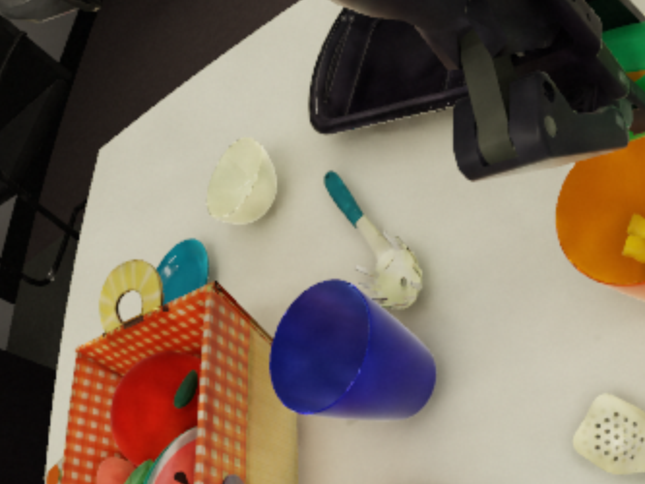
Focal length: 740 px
| the blue cup seen at (326, 324) z-depth | 45 cm |
| pixel (239, 291) depth (from camera) | 62 cm |
| the blue cup seen at (326, 324) to pixel (570, 35) dist | 28 cm |
| viewer distance to pixel (268, 339) | 51 cm |
| proximity winner pixel (326, 62) vs pixel (413, 22) | pixel (413, 22) |
| deeper of pixel (551, 179) and pixel (587, 30) | pixel (551, 179) |
| depth to pixel (570, 35) | 19 cm |
| distance pixel (326, 62) to pixel (268, 339) | 25 cm |
